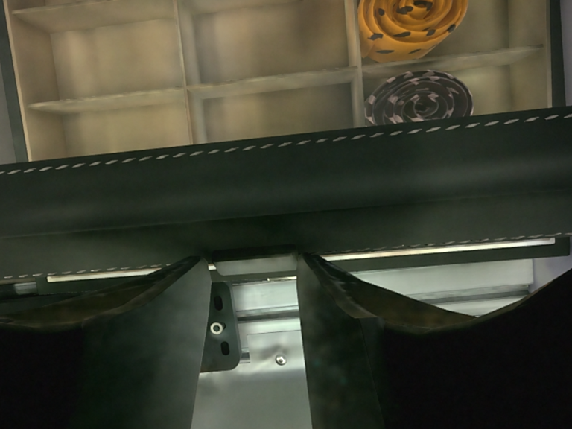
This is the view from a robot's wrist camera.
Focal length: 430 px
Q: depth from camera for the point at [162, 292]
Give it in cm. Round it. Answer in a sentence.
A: From where the picture was taken, the point at [162, 292] is about 7 centimetres away.
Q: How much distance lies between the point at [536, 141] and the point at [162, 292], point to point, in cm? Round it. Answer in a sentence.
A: A straight line from the point at [536, 141] to the point at [162, 292] would be 9 centimetres long.
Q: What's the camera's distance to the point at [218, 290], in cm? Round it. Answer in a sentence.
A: The z-distance from the camera to the point at [218, 290] is 31 centimetres.
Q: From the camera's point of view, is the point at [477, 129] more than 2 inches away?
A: yes
